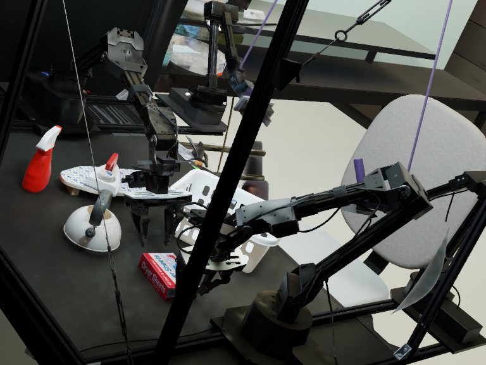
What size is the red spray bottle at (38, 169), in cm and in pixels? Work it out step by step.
Actual size ≈ 8.5 cm
Endpoints: (32, 191), (43, 156)
Size in pixels = √((43 − 32)² + (191 − 156)²) = 37 px
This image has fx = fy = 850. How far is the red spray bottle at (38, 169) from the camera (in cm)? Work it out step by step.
Distance = focal length × actual size ÷ size in pixels = 850 × 8.5 ÷ 37 = 195.3 cm
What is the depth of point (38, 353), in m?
1.565
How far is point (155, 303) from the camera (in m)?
1.712
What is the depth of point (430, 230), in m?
2.521
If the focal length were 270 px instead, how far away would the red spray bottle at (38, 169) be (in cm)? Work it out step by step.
Distance = focal length × actual size ÷ size in pixels = 270 × 8.5 ÷ 37 = 62.0 cm
